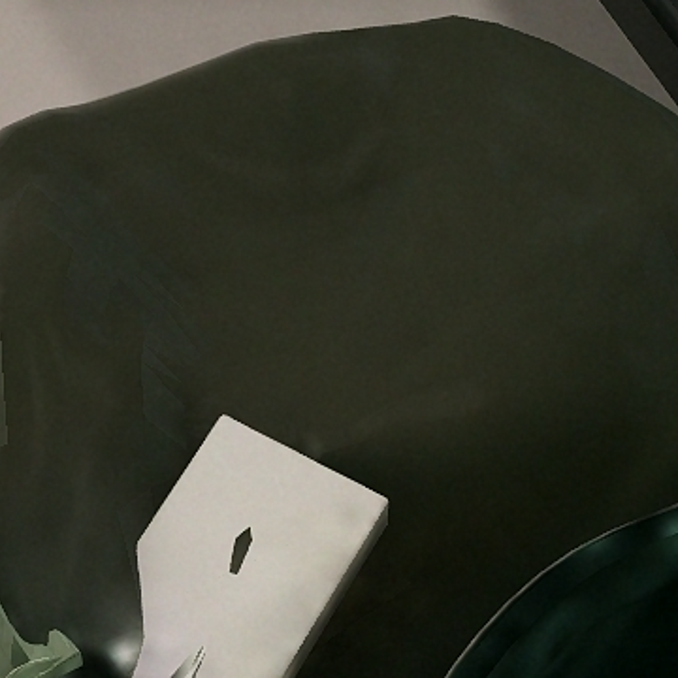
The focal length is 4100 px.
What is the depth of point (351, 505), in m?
0.819
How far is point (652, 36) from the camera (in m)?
0.988
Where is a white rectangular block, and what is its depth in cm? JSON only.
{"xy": [275, 582], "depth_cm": 81.0}
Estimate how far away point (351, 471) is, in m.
0.832
